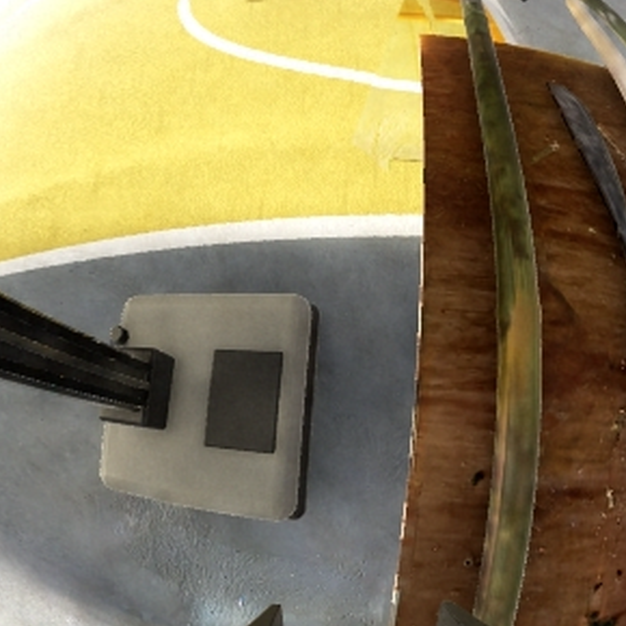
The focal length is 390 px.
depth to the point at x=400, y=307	963 mm
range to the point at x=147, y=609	788 mm
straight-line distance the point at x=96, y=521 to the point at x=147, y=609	294 mm
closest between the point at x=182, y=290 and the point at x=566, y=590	the point at x=566, y=590
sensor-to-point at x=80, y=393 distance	527 mm
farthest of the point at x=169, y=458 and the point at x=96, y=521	the point at x=96, y=521
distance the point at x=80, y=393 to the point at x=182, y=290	594 mm
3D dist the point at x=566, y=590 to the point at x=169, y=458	742 mm
